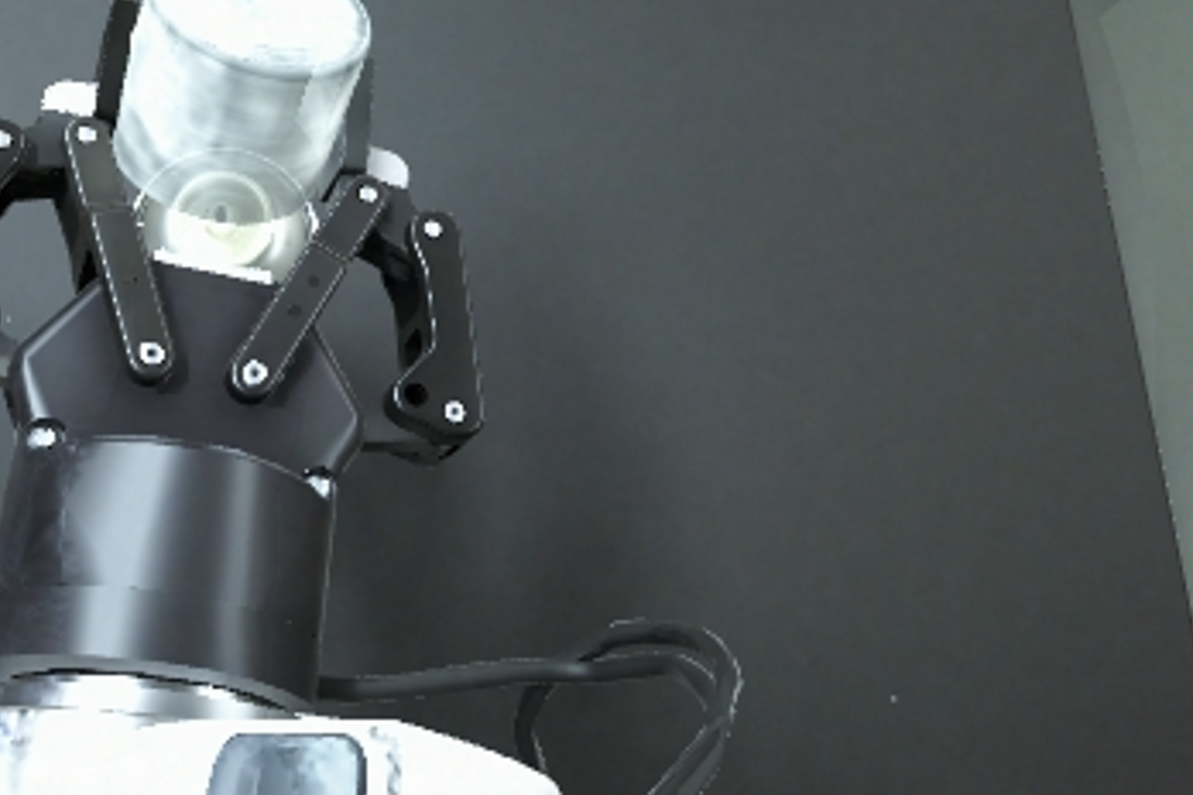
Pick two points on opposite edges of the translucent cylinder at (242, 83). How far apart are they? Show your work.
Physical span ≈ 5.6 cm
Edge pixels: (130, 46), (342, 116)
Apparent span = √((342 - 130)² + (116 - 46)²) = 223 px
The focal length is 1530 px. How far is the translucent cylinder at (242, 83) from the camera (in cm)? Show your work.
Depth = focal length × physical span / apparent span = 1530 × 5.6 / 223 = 38.4 cm
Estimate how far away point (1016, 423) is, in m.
0.639
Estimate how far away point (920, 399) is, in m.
0.640
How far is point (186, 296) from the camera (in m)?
0.362
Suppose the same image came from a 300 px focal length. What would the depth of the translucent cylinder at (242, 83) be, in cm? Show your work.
Depth = focal length × physical span / apparent span = 300 × 5.6 / 223 = 7.5 cm
